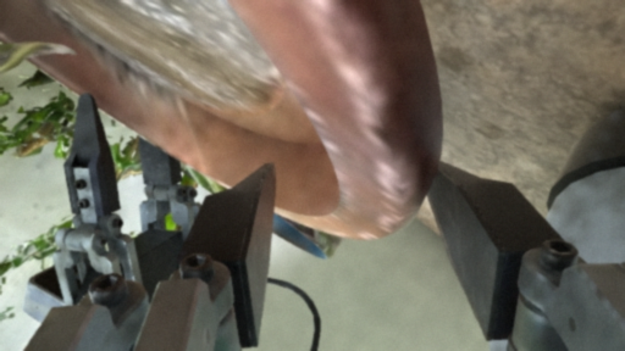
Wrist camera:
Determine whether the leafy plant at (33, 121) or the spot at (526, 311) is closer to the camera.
The spot at (526, 311)
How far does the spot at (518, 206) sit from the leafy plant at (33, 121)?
About 55.2cm
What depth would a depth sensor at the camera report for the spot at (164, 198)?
About 28.8cm
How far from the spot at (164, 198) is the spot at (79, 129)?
About 7.3cm
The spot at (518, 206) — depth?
About 9.3cm
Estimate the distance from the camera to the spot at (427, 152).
About 7.2cm
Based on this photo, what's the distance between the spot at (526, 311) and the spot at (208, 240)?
About 5.6cm
